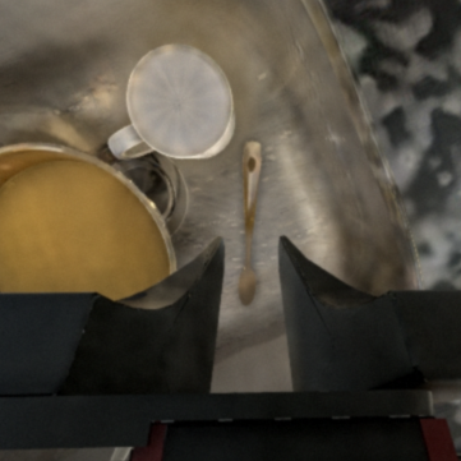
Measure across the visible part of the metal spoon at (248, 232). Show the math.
True size ≈ 18.8 cm
Endpoints: (246, 306), (252, 141)
Size in the image = √((252 - 246)² + (306 - 141)²) = 165 px
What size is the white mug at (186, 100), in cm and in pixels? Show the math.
True size ≈ 8.2 cm
Endpoints: (126, 102), (232, 100)
Size in the image = √((232 - 126)² + (102 - 100)²) = 106 px
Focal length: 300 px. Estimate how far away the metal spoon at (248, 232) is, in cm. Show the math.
Depth = focal length · true size / size in the image = 300 · 18.8 / 165 = 34.2 cm
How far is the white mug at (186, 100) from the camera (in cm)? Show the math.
Depth = focal length · true size / size in the image = 300 · 8.2 / 106 = 23.2 cm
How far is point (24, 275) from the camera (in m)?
0.29
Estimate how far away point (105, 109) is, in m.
0.31
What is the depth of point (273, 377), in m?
0.28
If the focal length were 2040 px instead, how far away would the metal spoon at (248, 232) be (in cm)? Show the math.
Depth = focal length · true size / size in the image = 2040 · 18.8 / 165 = 232.4 cm
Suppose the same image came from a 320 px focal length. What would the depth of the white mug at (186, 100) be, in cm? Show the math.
Depth = focal length · true size / size in the image = 320 · 8.2 / 106 = 24.8 cm
